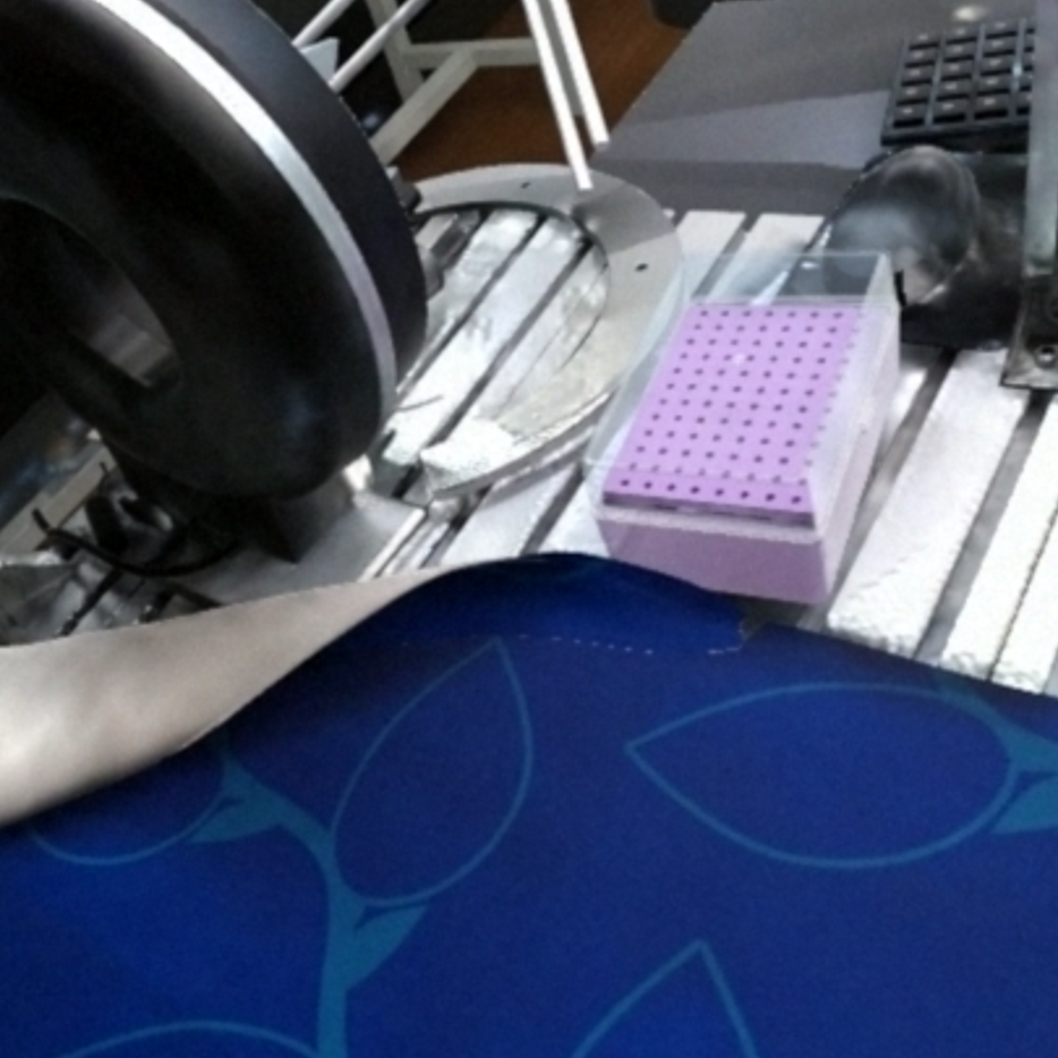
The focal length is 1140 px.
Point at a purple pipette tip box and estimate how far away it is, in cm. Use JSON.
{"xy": [769, 359], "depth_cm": 41.3}
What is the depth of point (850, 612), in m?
0.405
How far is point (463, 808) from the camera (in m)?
0.406
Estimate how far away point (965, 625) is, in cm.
38.6
